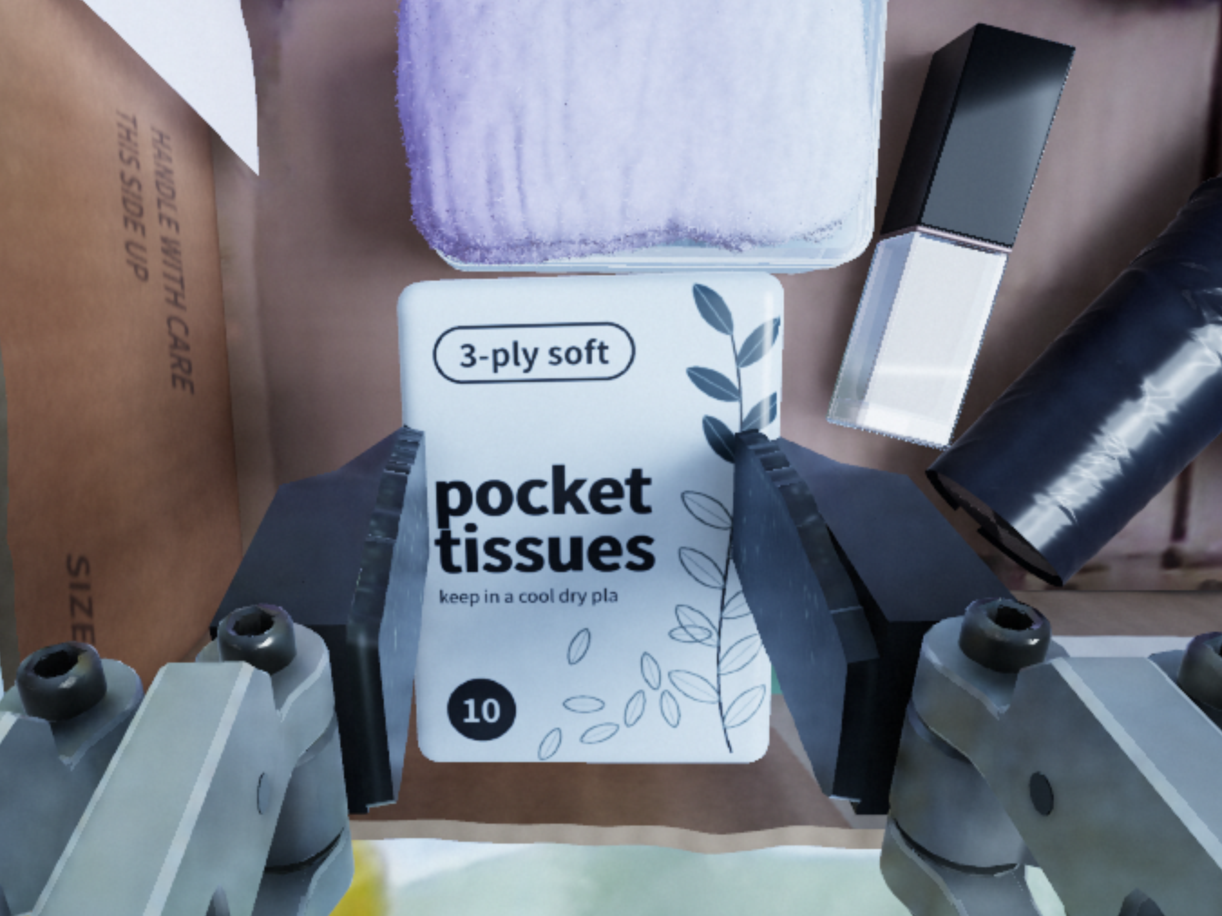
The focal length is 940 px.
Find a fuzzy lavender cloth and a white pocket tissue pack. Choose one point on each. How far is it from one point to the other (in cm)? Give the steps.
Fuzzy lavender cloth: at (645, 51), depth ≈ 15.2 cm
White pocket tissue pack: at (569, 562), depth ≈ 11.8 cm
Gap in the image plane ≈ 8.0 cm
Depth gap = 15.2 − 11.8 = 3.4 cm
Total distance = √(gap in the image plane² + depth gap²) = √(8.0² + 3.4²) = 8.7 cm
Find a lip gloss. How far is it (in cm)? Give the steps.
Location: (945, 239)
Edge pixels: (886, 436), (1010, 31)
Apparent span = √((1010 − 886)² + (436 − 31)²) = 424 px
Real span ≈ 8.3 cm
Depth = focal length × real span ÷ apparent span = 940 × 8.3 ÷ 424 = 18.4 cm
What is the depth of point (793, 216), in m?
0.159
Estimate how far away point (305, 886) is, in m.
0.071
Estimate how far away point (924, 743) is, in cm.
6.9
